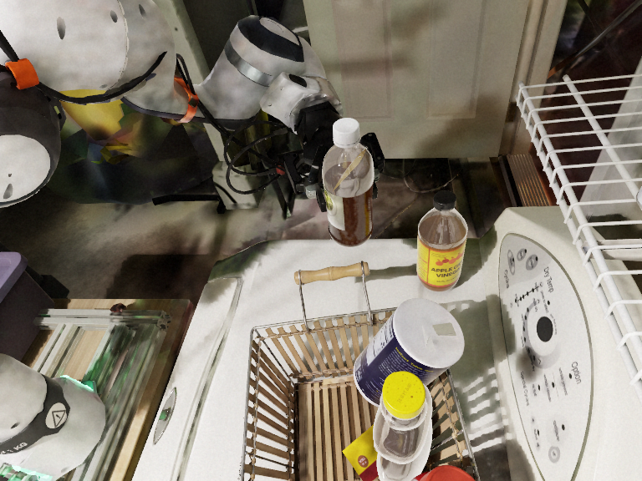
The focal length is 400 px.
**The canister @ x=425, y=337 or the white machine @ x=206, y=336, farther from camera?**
The white machine.

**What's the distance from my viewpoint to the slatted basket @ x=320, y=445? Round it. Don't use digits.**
Twenty-one inches.

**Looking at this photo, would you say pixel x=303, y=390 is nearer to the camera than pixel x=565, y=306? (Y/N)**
N.

